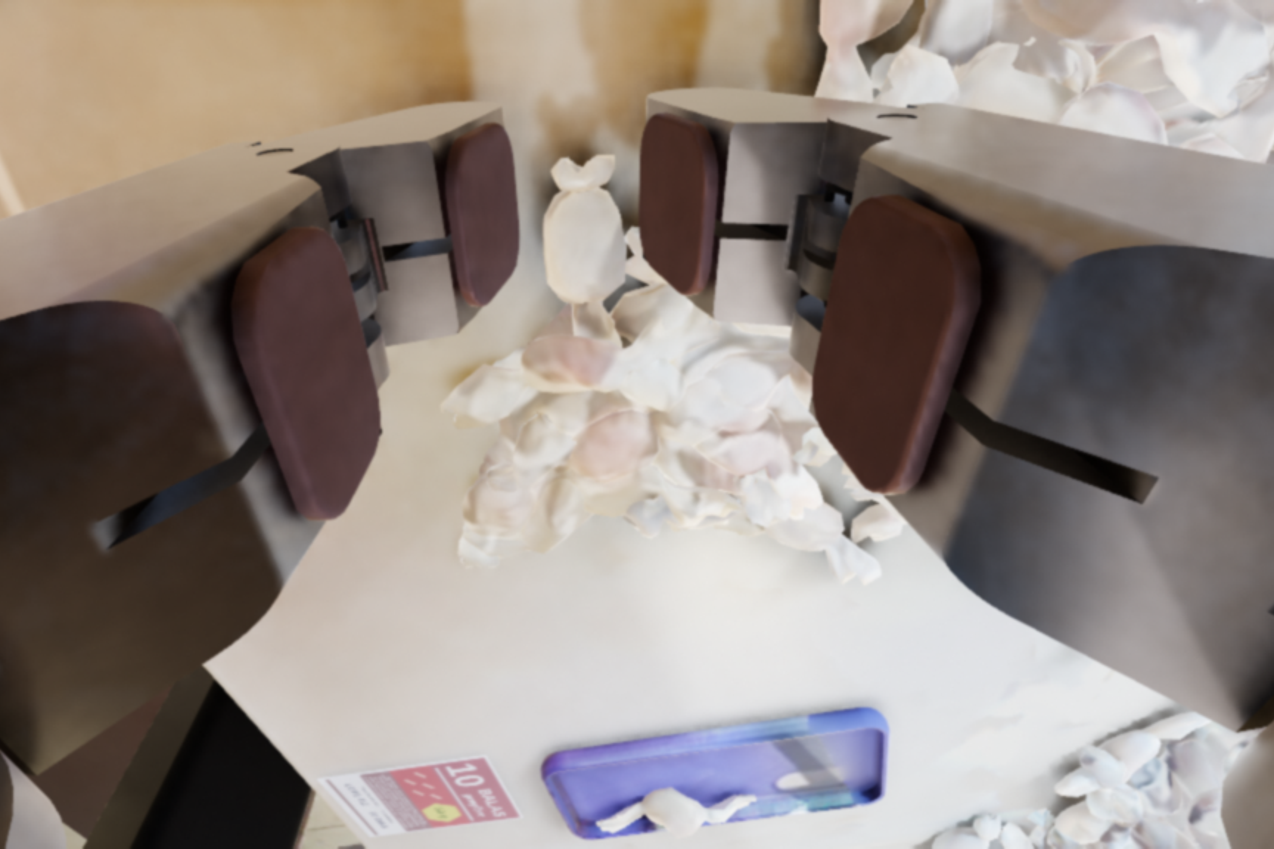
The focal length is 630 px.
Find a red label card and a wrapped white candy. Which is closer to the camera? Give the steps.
Red label card: pixel (407, 805), depth ≈ 33.7 cm
Wrapped white candy: pixel (586, 229), depth ≈ 15.4 cm
Compare the depths: 15.4 < 33.7
Closer: wrapped white candy
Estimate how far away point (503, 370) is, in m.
0.186
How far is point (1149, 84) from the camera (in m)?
0.139
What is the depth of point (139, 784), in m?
0.580
